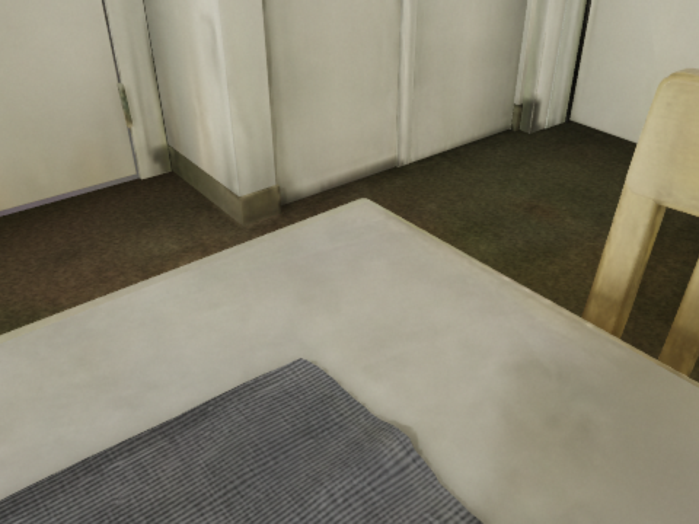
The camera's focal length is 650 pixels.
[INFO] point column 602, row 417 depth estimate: 38 centimetres
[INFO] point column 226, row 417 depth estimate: 38 centimetres
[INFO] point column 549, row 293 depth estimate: 177 centimetres
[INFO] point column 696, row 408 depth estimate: 39 centimetres
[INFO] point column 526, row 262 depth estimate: 189 centimetres
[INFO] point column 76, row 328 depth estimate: 45 centimetres
